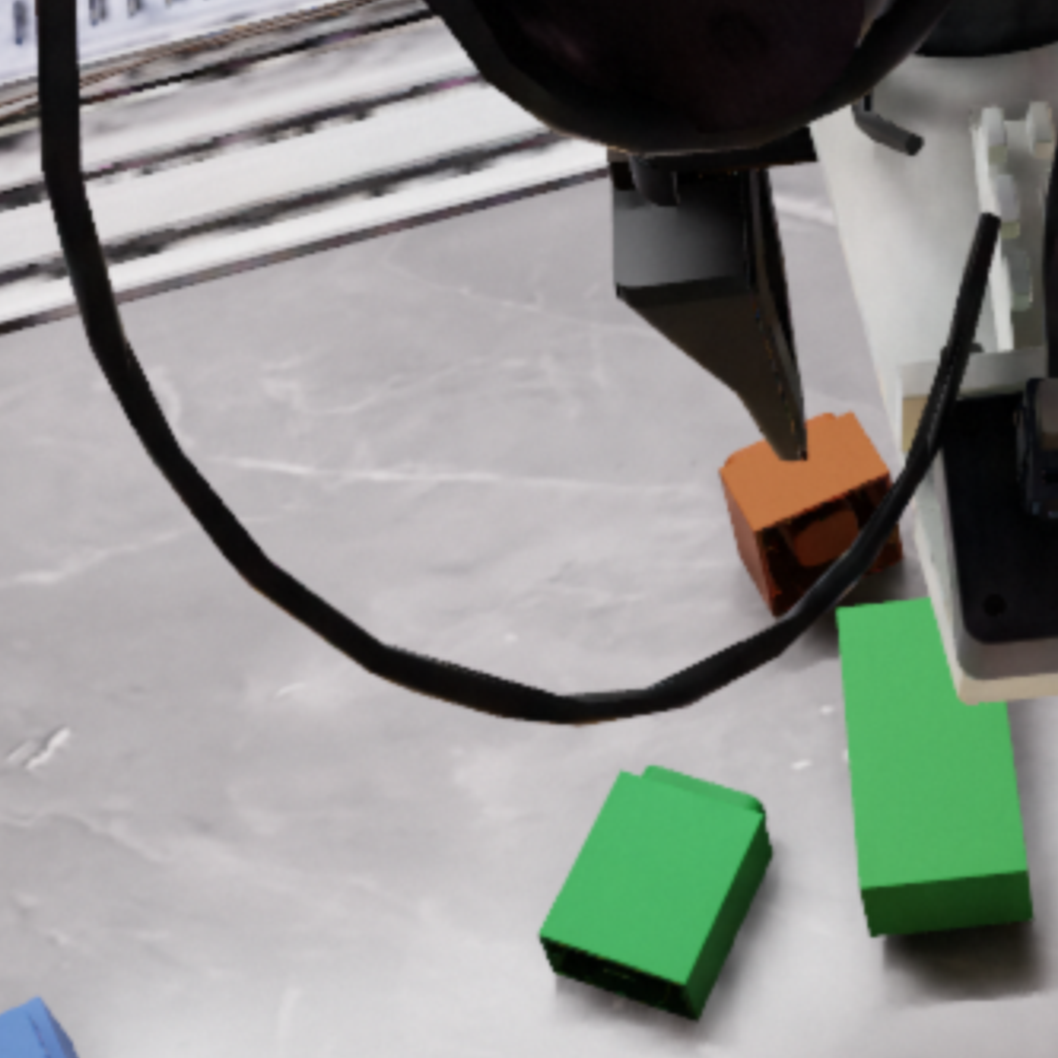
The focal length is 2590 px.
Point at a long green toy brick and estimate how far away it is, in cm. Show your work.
Location: (938, 770)
Endpoints: (912, 601), (949, 927)
Size in the image = sqrt((949 - 912)^2 + (927 - 601)^2) = 328 px
Physical size ≈ 6.6 cm
Distance = focal length * physical size / size in the image = 2590 * 6.6 / 328 = 52.1 cm
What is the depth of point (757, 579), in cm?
56.2
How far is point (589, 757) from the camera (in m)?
0.55
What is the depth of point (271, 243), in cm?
65.7
